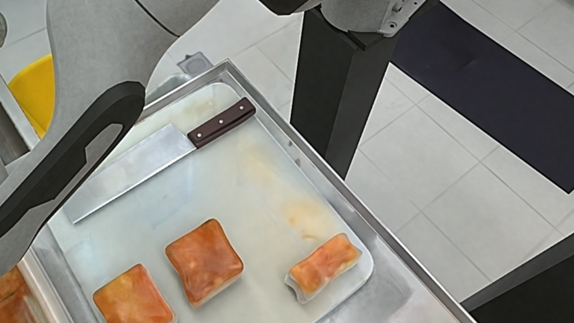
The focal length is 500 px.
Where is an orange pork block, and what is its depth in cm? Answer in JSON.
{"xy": [220, 265], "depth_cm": 61.8}
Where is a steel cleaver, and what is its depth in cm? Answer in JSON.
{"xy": [138, 161], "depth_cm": 74.9}
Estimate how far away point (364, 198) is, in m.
1.65
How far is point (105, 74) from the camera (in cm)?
40.0
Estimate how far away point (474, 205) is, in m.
1.63
